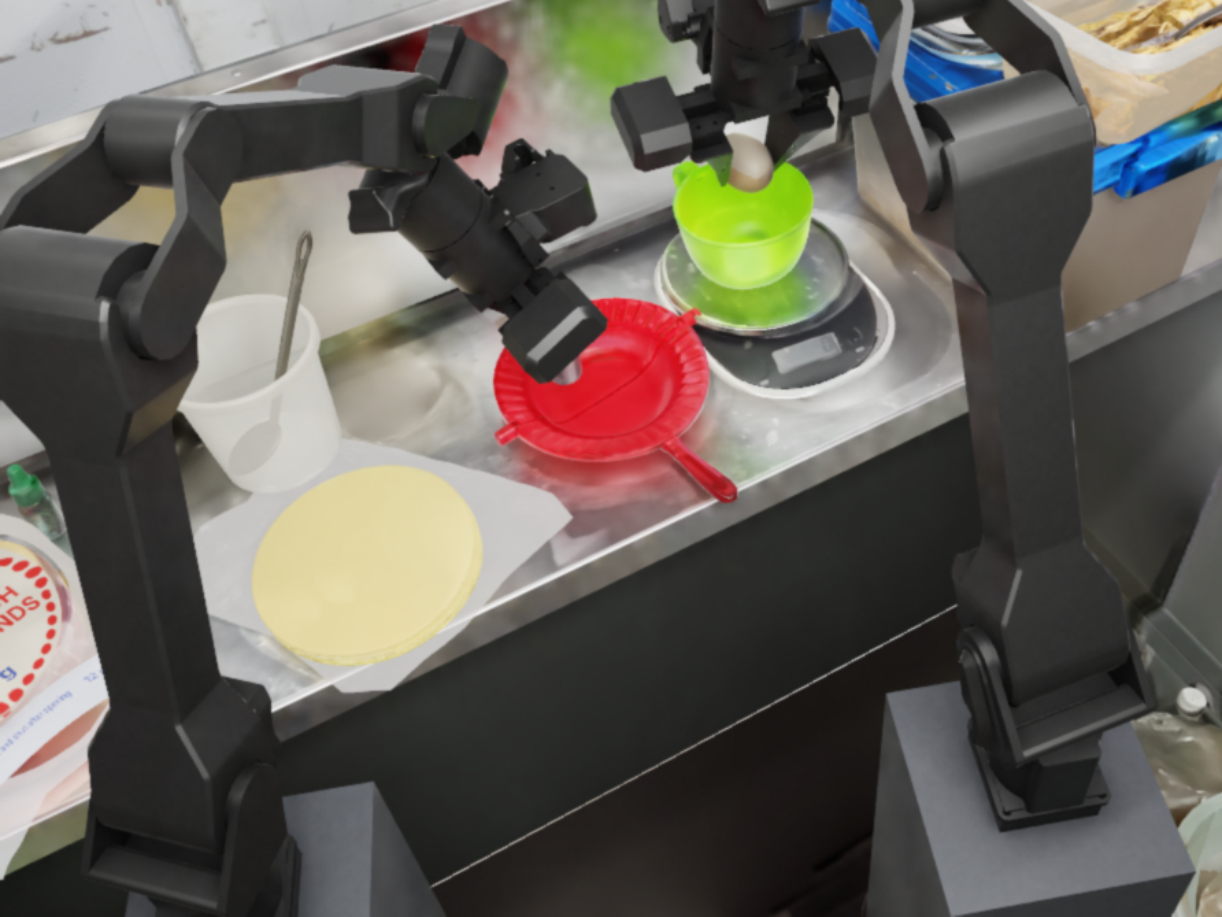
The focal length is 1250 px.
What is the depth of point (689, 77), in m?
0.994
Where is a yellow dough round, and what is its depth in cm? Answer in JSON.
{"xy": [366, 565], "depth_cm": 85.2}
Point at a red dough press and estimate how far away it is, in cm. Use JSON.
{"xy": [632, 362], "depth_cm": 98.1}
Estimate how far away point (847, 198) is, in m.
1.122
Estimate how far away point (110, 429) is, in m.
0.505
